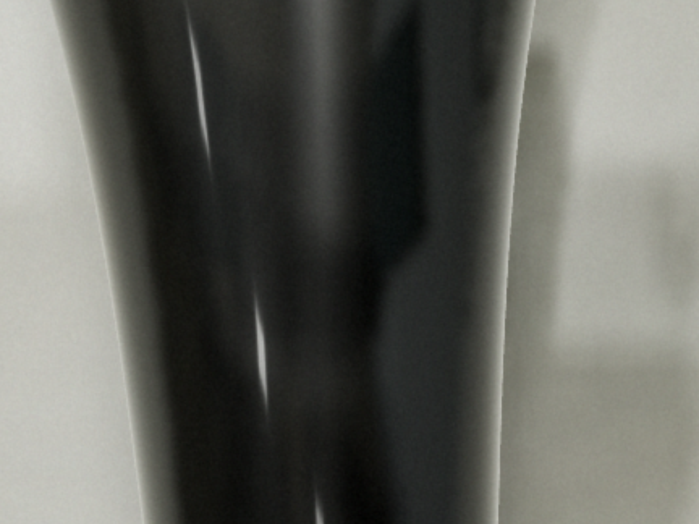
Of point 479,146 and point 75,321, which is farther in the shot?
point 75,321

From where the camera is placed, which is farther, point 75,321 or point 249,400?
point 75,321

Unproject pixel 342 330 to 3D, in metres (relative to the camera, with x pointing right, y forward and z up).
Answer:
(-0.001, 0.095, -0.007)

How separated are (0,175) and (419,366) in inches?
3.27

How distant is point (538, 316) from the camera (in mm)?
150

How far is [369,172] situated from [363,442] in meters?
0.03

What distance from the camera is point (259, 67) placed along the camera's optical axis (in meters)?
0.09

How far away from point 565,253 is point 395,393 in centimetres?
6.2

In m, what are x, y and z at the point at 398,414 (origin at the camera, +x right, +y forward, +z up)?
(0.005, 0.098, -0.016)

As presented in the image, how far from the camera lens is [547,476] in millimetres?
149

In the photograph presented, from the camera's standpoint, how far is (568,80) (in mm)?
150

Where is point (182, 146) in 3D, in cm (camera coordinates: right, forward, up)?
(-1.7, 9.3, 1.2)

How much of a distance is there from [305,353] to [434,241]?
18 mm

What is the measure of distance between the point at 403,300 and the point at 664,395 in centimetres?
7.2

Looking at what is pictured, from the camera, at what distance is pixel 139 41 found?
0.301 feet

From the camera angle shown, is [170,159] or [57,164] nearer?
[170,159]

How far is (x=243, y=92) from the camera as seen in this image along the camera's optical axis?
0.294ft

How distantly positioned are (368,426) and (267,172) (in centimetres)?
2.9

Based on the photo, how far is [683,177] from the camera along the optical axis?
15.1 centimetres

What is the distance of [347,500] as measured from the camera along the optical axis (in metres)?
0.10

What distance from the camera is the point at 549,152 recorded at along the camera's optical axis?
0.492 feet
